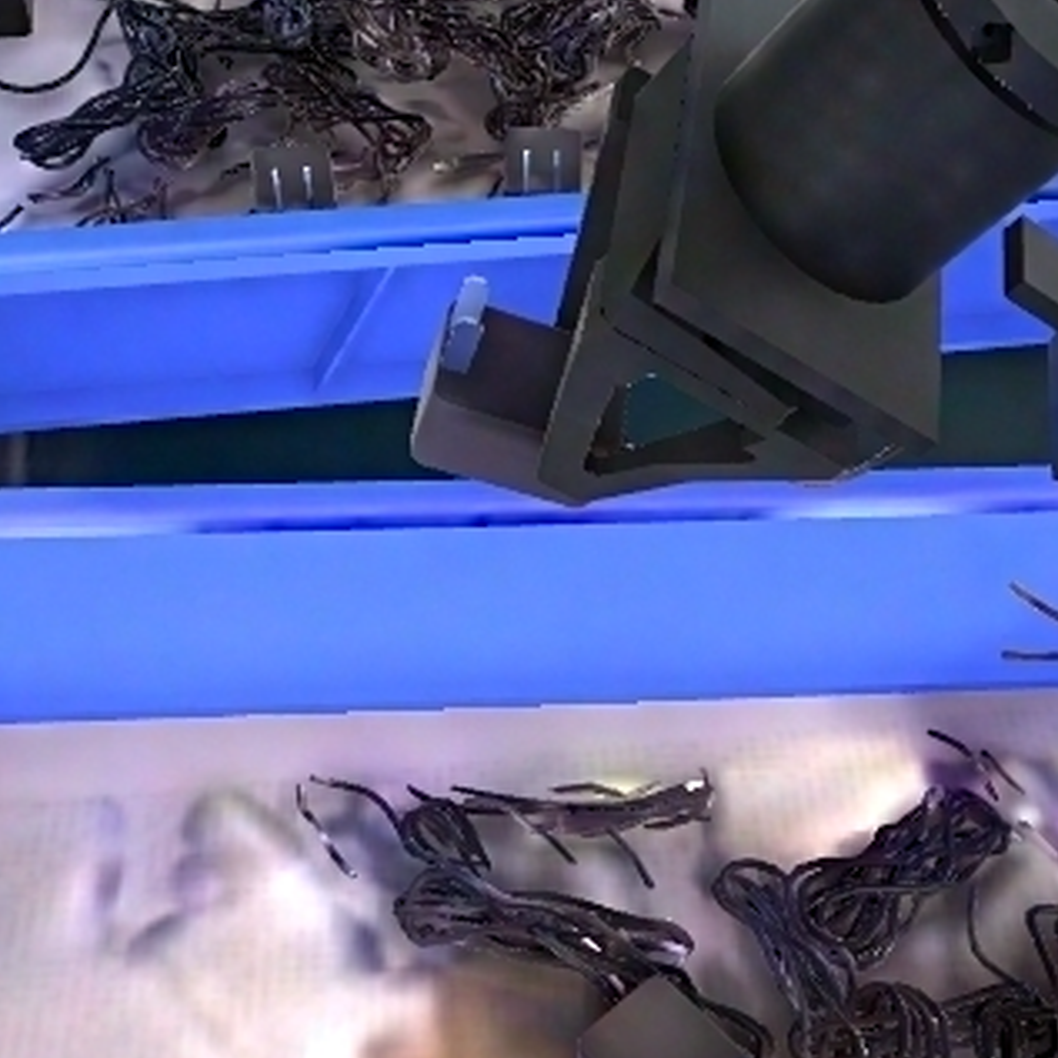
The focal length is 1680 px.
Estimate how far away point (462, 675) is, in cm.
56.1
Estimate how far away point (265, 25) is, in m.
0.766
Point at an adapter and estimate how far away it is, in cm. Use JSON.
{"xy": [512, 392], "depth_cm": 39.3}
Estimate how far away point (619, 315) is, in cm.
32.7
